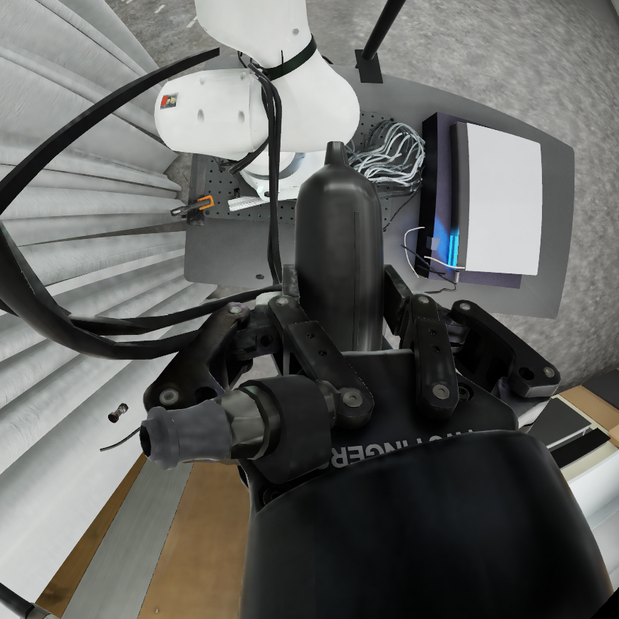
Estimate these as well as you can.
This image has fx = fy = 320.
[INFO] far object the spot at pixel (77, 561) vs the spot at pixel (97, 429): The spot at pixel (77, 561)
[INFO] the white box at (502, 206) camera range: 629 mm
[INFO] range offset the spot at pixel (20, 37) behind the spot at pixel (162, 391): 205 mm
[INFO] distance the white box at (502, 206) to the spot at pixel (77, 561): 1948 mm
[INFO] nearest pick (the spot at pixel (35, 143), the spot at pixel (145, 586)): The spot at pixel (35, 143)
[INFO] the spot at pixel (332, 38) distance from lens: 1262 mm
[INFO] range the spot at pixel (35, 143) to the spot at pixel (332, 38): 1543 mm
